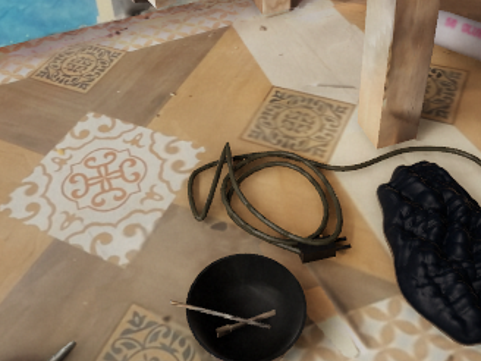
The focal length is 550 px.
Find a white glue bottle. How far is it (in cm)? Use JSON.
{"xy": [478, 46], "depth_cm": 70.0}
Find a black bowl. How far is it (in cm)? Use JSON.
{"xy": [254, 283], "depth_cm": 50.9}
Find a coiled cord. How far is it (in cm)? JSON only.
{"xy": [313, 244], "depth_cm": 53.0}
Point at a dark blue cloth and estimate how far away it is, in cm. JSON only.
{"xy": [450, 288], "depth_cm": 47.0}
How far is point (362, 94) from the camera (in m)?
0.63
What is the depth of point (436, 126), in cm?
64.7
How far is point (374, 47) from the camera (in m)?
0.57
